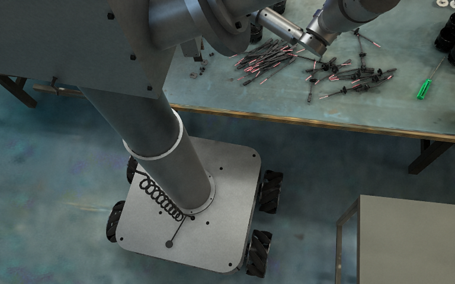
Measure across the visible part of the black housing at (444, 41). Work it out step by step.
Physical size ≈ 7.3 cm
Endpoints: (444, 27), (444, 51)
Apparent size = 51 - 27 = 24 px
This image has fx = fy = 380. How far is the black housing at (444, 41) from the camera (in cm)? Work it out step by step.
Depth = focal length × physical size / apparent size = 380 × 7.3 / 24 = 115.6 cm
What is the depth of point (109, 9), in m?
0.388
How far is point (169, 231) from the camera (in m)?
1.413
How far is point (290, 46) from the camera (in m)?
1.212
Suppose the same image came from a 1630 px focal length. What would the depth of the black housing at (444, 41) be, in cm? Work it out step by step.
Depth = focal length × physical size / apparent size = 1630 × 7.3 / 24 = 495.8 cm
